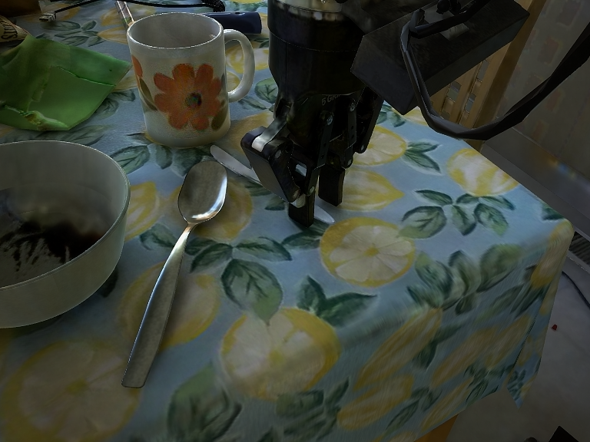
Could you tell me the width of the white mug in millimetres? 119
